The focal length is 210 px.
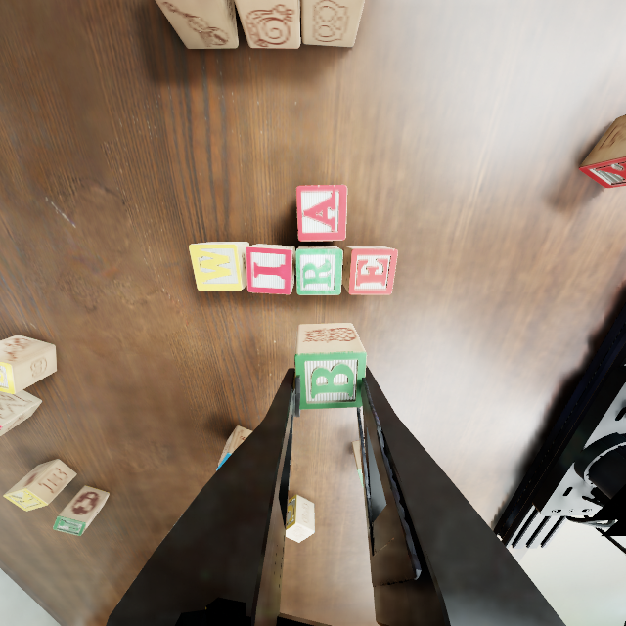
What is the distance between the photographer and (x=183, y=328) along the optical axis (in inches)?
7.18

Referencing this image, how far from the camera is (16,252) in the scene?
15.7 centimetres

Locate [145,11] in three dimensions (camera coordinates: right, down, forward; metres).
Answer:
(-0.091, -0.163, 0.114)

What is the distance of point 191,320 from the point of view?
180 mm

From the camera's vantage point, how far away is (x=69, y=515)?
0.754 ft

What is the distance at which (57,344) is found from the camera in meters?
0.186

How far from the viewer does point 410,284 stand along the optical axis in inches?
6.77

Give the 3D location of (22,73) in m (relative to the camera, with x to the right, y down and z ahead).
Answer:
(-0.169, -0.139, 0.122)

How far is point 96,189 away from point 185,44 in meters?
0.104

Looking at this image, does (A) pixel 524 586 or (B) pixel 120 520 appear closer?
(A) pixel 524 586

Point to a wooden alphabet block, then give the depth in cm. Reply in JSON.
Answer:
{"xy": [21, 362], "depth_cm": 16.3}

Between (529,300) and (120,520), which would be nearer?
(529,300)

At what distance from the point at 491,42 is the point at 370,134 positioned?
0.258 ft

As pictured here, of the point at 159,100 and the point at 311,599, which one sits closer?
the point at 159,100

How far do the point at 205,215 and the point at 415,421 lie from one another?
274mm

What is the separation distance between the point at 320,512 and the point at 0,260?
413 mm

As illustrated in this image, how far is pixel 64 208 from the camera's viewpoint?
14.8cm

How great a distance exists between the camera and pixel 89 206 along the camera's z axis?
0.484 feet
